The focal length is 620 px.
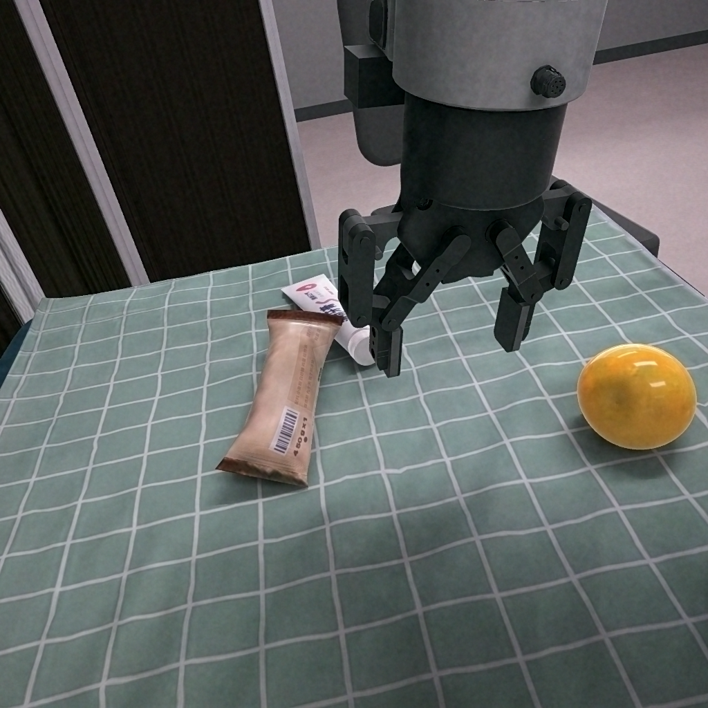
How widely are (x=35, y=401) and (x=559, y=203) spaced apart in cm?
52.1

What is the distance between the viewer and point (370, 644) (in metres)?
0.361

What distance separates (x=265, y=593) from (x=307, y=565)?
1.25 inches

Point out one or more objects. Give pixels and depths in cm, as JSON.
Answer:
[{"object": "yellow pear", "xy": [650, 386], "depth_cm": 41.2}]

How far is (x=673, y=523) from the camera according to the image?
39.6 cm

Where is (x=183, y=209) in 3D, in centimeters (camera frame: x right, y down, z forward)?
(-38.9, -33.1, 141.7)

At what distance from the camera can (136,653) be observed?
377 millimetres

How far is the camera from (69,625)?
40.4cm

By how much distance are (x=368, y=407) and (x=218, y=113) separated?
3.606ft

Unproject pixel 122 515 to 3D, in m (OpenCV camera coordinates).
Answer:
(-0.176, 0.123, 0.473)

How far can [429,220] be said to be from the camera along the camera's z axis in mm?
312

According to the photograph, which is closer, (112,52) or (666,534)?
(666,534)

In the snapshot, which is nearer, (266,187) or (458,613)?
(458,613)

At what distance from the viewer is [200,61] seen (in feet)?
4.382

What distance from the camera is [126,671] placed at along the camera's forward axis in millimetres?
369

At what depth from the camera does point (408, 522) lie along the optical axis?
0.428 metres

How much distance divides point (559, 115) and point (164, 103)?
3.992 feet
